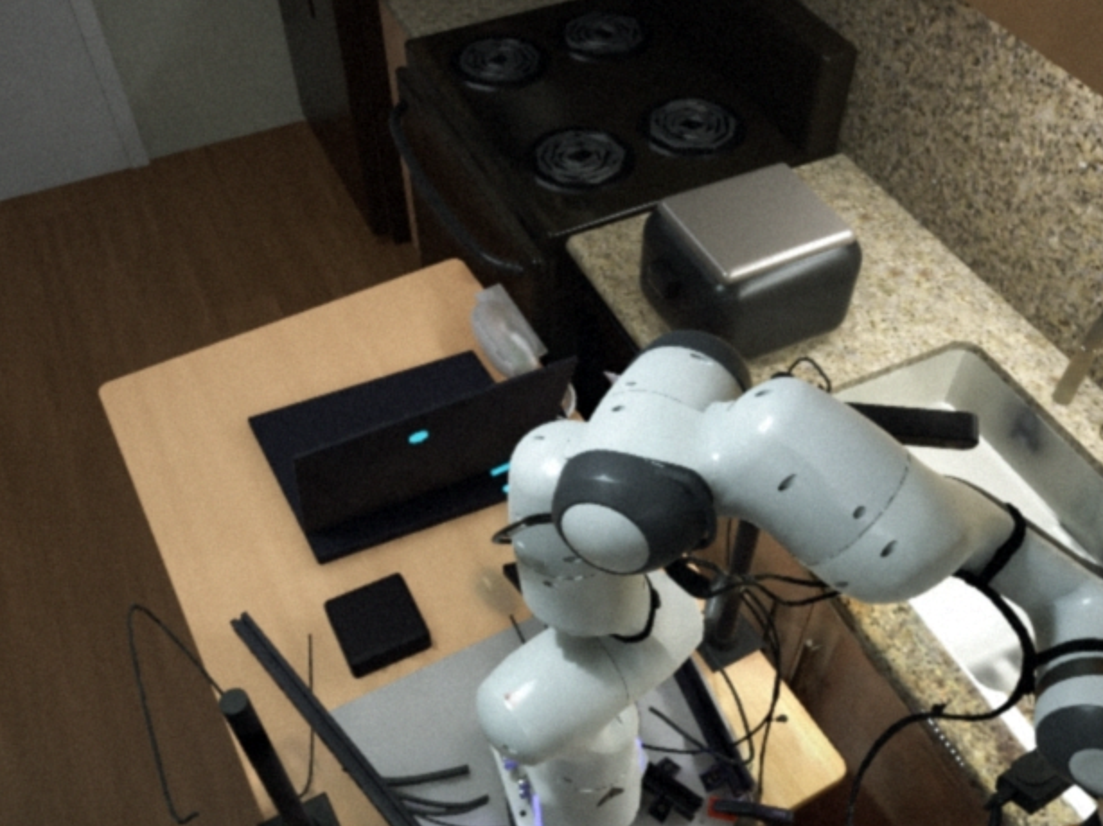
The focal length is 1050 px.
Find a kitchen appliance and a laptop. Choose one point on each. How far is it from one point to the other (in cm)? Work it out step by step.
Kitchen appliance: at (773, 234), depth ≈ 159.0 cm
Laptop: at (453, 449), depth ≈ 152.9 cm
Difference across the image ≈ 57.9 cm
Depth difference = 159.0 - 152.9 = 6.1 cm
Straight-line distance = √(difference across the image² + depth difference²) = √(57.9² + 6.1²) = 58.2 cm
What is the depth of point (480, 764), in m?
1.378
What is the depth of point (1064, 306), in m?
1.694
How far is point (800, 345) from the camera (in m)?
1.746
